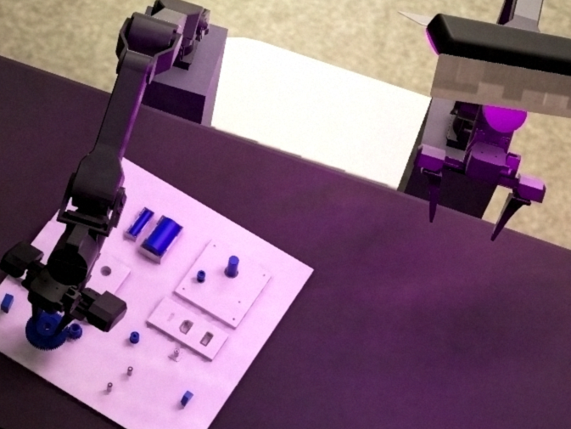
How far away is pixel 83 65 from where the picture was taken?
389.7 centimetres

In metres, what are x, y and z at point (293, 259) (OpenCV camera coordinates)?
(0.012, 0.070, 2.760)

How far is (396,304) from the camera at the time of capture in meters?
2.753

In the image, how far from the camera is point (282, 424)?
263.2cm

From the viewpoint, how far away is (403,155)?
3.550 m

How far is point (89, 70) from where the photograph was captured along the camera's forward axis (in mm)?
3894

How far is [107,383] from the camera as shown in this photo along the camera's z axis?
8.596 ft

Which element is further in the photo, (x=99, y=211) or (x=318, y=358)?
(x=318, y=358)

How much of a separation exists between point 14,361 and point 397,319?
58.9 centimetres

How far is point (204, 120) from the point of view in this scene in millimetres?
3033

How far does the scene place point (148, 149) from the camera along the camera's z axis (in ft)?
9.279

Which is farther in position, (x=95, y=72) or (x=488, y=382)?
(x=95, y=72)

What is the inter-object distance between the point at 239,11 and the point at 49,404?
1.622 m

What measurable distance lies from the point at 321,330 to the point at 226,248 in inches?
7.64

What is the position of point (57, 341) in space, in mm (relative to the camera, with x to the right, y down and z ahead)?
(-335, 187, 2595)

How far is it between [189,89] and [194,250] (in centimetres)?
30.0

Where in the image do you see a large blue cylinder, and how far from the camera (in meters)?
(164, 241), 2.712 meters

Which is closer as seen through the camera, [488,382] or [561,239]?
[488,382]
